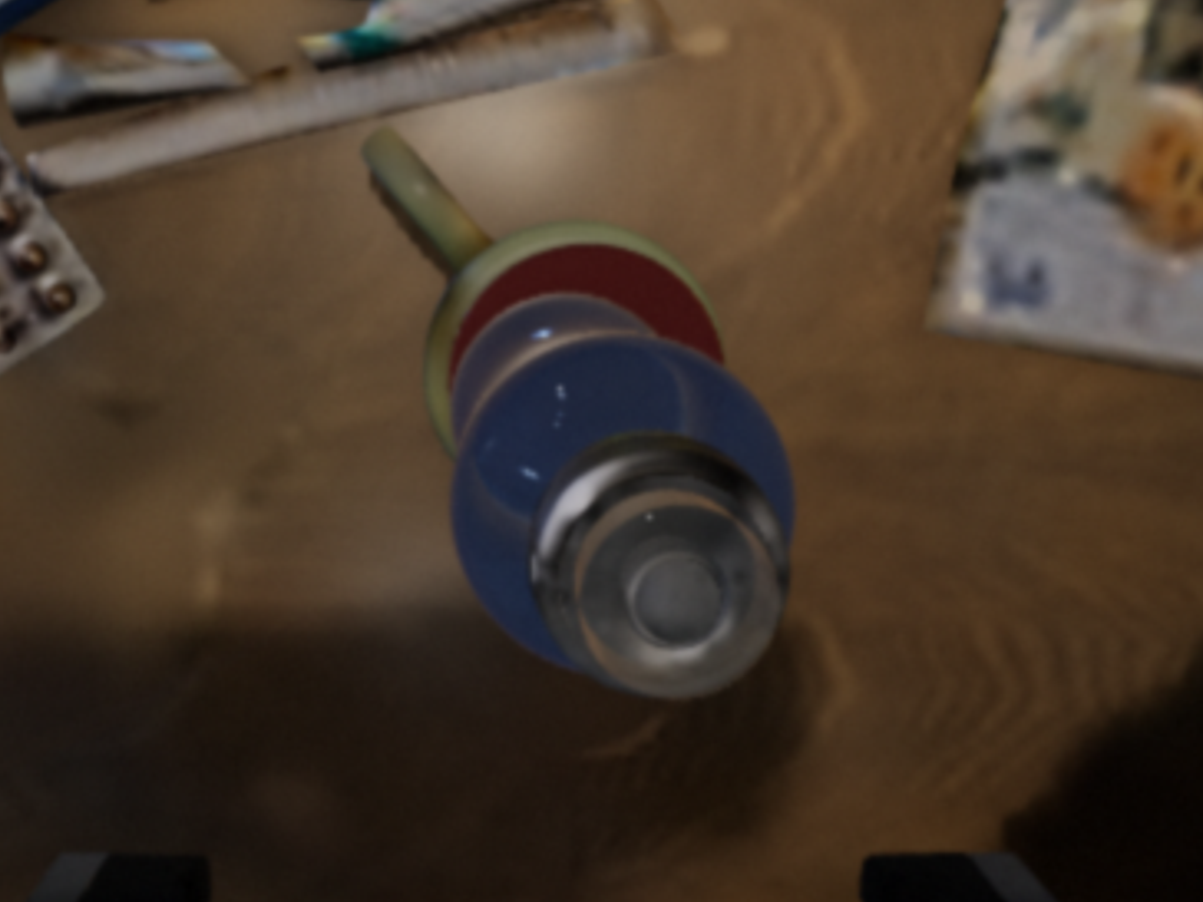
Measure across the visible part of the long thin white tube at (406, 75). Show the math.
True size ≈ 24.3 cm
Edges: (30, 162), (667, 16)
Size in pixels = √((667 - 30)² + (162 - 16)²) = 654 px
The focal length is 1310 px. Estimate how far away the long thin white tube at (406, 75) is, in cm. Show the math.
Depth = focal length × true size / size in pixels = 1310 × 24.3 / 654 = 48.7 cm
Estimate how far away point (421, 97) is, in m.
0.490
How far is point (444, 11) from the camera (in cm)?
47.7
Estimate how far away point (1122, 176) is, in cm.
49.5
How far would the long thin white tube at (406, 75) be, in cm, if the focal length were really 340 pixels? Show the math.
Depth = focal length × true size / size in pixels = 340 × 24.3 / 654 = 12.6 cm
